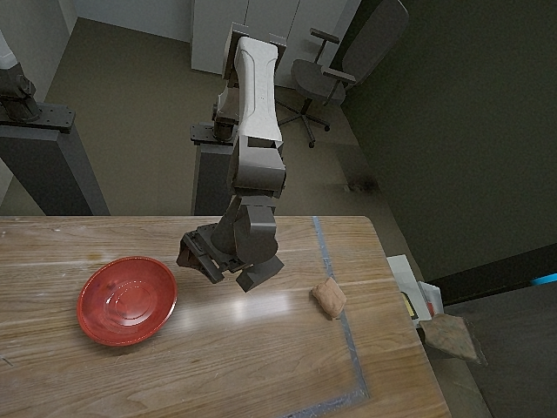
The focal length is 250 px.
The camera sees point x=376, y=227 at a depth of 2.096 meters.
Of point x=254, y=160 and the red bowl at x=148, y=300, the lower depth value goes to point x=254, y=160.
Point x=305, y=182 has a depth from the camera of 2.110 meters.
Of point x=507, y=350 and point x=234, y=172, the one sitting further away is point x=507, y=350.
Looking through the camera, point x=337, y=221 is about 0.821 meters away.
The distance between the camera and point x=530, y=205 comes out to 1.382 meters.
